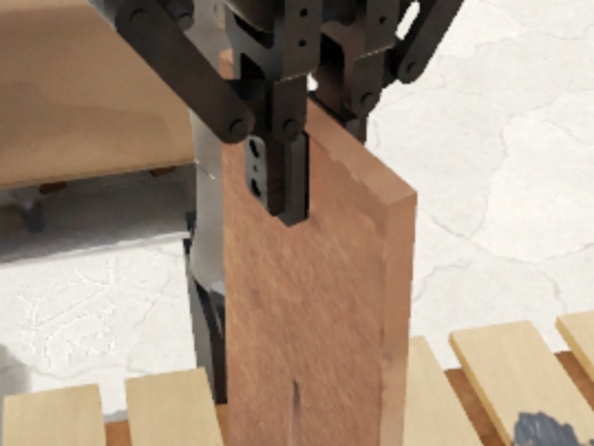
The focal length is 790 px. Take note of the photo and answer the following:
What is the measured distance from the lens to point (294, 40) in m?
0.21

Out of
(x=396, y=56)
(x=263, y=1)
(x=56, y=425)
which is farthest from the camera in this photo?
(x=56, y=425)

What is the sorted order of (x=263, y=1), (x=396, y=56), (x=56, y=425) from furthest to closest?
(x=56, y=425) → (x=396, y=56) → (x=263, y=1)

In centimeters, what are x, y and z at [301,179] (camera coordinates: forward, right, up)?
(25.2, 0.1, 1.4)

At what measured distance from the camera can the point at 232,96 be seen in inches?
8.47

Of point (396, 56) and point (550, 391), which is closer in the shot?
point (396, 56)

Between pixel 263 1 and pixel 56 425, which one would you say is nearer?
pixel 263 1

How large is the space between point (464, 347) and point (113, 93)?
772 mm

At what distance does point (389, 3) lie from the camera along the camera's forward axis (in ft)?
0.72

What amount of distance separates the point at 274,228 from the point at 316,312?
0.112 feet

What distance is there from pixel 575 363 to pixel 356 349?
0.63 meters

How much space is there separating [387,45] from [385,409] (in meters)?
0.12

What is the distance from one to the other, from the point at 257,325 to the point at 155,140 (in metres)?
1.09

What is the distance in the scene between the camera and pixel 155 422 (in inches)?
29.77

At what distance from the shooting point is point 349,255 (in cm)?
24.9

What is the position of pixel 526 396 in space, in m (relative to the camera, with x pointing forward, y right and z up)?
(0.774, 0.221, -0.165)

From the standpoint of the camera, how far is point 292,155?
243 millimetres

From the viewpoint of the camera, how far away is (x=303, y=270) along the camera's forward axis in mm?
285

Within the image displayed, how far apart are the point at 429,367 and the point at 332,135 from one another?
0.59m

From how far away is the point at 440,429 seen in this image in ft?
2.45

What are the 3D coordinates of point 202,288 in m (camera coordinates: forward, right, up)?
(0.846, -0.099, -0.067)

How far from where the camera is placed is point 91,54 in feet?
4.13
